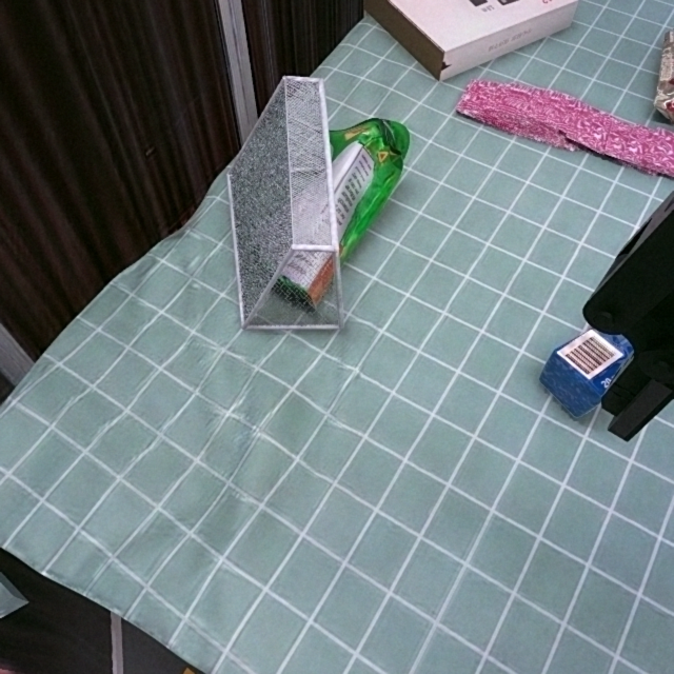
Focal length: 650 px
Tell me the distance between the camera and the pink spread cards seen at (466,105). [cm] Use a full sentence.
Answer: The pink spread cards seen at (466,105) are at a depth of 72.9 centimetres.
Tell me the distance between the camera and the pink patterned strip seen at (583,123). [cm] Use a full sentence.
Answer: The pink patterned strip seen at (583,123) is at a depth of 70.7 centimetres.
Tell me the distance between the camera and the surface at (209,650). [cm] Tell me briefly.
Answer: The surface at (209,650) is at a depth of 44.7 centimetres.
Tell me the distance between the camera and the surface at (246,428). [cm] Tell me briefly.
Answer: The surface at (246,428) is at a depth of 53.0 centimetres.
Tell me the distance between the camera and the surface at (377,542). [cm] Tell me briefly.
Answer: The surface at (377,542) is at a depth of 48.9 centimetres.
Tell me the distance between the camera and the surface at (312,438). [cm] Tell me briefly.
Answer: The surface at (312,438) is at a depth of 53.4 centimetres.
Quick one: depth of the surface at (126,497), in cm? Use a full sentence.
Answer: Measured from the camera, the surface at (126,497) is 50.5 centimetres away.
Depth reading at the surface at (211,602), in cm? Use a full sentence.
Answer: In this image, the depth of the surface at (211,602) is roughly 45.9 centimetres.
